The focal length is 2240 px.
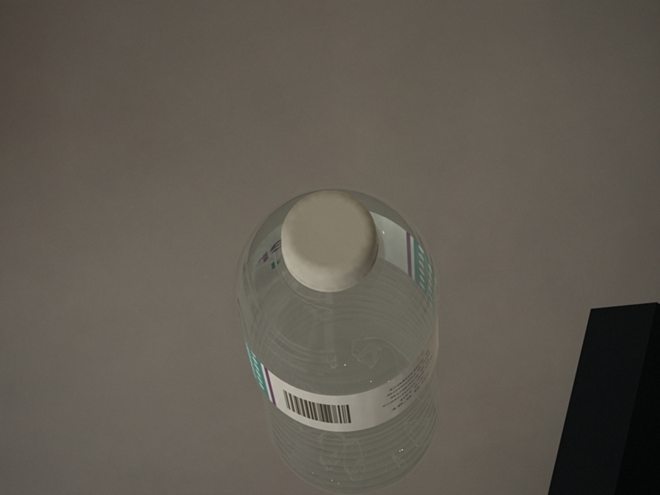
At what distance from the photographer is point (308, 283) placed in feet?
2.14

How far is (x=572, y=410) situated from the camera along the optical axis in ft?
2.08

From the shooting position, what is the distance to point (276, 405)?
2.408 ft

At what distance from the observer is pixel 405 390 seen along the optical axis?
0.71 metres

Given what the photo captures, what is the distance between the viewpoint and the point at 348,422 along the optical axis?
0.72 meters

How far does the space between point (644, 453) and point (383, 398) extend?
0.375ft

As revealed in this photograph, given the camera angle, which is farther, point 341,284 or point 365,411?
point 365,411

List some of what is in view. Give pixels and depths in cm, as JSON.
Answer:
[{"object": "water bottle", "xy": [381, 391], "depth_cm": 70.0}]

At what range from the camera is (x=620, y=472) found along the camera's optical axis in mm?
610

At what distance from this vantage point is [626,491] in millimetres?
611

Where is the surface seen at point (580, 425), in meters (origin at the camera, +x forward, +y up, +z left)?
(0.629, -0.050, -0.070)

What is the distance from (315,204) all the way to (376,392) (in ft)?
0.25

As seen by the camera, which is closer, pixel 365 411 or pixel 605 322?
pixel 605 322

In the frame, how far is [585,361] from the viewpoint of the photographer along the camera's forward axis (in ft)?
2.09

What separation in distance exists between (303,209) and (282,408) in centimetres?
10.1

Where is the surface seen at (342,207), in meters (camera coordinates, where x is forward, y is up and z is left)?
(0.651, 0.012, -0.004)

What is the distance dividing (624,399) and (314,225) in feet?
0.34

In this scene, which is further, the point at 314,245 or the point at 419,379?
the point at 419,379
